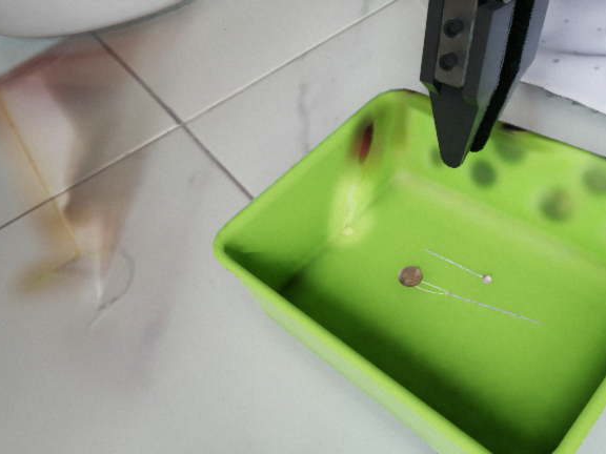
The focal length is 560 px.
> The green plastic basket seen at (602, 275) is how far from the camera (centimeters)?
23.4 centimetres.
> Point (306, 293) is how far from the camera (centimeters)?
26.4 centimetres.
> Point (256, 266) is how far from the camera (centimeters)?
25.1 centimetres.
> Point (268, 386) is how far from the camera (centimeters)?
24.0 centimetres.
